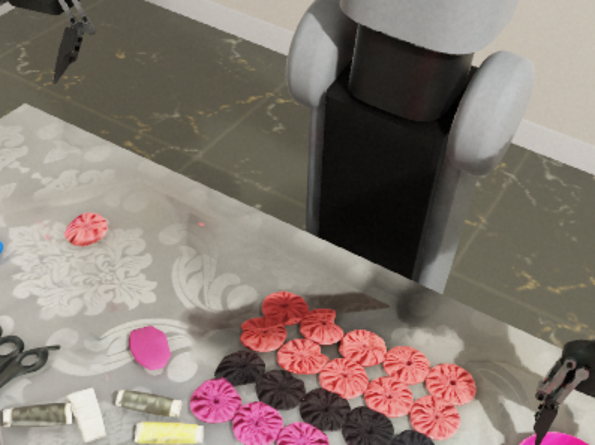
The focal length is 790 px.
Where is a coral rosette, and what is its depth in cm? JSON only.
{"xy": [80, 234], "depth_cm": 90.0}
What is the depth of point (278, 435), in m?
0.74
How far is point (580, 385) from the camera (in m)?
0.69
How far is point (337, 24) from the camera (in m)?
0.91
